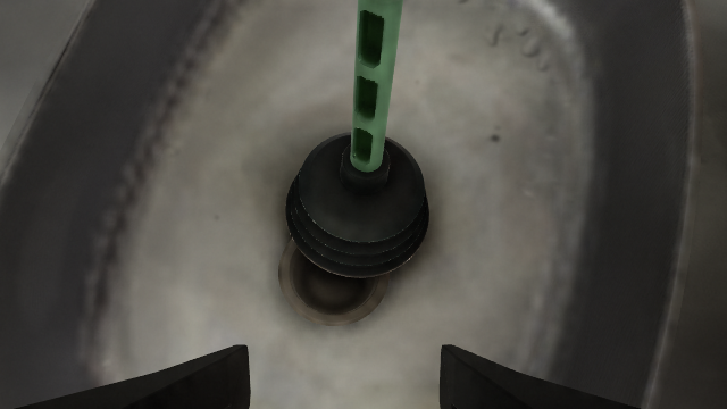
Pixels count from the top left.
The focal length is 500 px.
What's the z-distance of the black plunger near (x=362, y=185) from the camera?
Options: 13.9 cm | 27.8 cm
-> 27.8 cm
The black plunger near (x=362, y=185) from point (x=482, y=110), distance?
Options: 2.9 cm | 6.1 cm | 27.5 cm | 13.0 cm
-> 13.0 cm
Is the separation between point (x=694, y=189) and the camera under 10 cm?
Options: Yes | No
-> No
